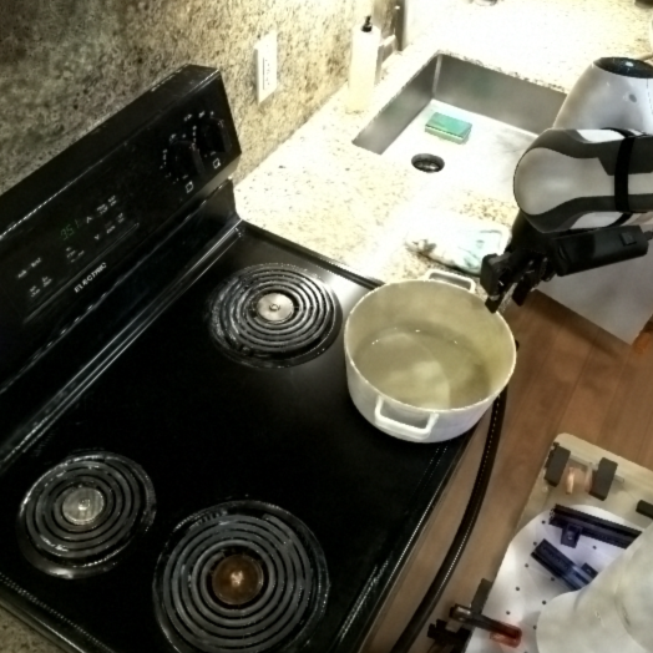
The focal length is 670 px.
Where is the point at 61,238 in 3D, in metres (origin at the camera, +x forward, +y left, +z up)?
(0.884, 0.351, 0.115)

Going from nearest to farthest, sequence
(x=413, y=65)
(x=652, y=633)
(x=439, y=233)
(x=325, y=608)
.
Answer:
1. (x=652, y=633)
2. (x=325, y=608)
3. (x=439, y=233)
4. (x=413, y=65)

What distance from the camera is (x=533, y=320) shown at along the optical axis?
2421 mm

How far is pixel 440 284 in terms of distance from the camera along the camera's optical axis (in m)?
1.04

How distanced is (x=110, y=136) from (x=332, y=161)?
2.133 feet

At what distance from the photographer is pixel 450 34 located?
192.0 centimetres

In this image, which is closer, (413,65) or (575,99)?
(575,99)

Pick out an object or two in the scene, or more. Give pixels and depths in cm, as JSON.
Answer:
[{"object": "cloth", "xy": [450, 231], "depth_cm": 134.8}, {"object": "white pot", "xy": [400, 378], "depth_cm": 104.2}, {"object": "stove coil", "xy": [274, 313], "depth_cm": 112.2}, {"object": "white soap bottle", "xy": [357, 90], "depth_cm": 160.9}]

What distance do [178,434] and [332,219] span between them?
603 mm

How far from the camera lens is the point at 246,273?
1.19 meters

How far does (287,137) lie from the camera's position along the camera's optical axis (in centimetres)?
156.1

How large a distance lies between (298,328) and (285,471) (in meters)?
0.26

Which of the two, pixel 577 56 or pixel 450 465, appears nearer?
pixel 450 465

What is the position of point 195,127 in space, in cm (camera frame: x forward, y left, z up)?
(105.6, 20.5, 30.5)

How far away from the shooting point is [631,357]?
233.8cm

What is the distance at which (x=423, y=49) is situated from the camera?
1.86 m

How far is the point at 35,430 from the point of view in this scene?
95.2cm

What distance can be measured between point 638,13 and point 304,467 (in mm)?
1838
